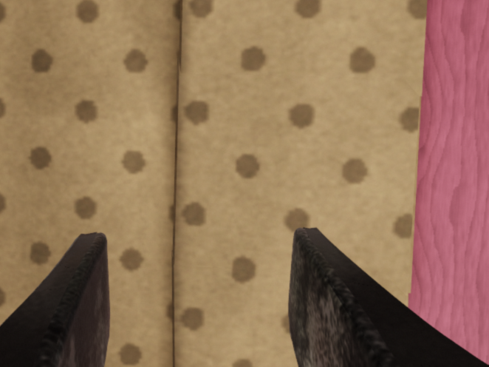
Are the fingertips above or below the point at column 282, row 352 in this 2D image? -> Above.
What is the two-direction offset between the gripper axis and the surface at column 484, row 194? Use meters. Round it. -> 0.10 meters to the right, 0.04 meters down.
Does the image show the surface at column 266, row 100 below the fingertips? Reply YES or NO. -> NO.
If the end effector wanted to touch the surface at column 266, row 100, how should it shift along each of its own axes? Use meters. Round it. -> 0.03 meters to the right, 0.01 meters down, 0.10 meters forward.
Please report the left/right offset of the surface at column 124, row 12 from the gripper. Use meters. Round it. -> 0.02 meters to the left.
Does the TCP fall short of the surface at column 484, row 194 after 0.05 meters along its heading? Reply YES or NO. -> YES.
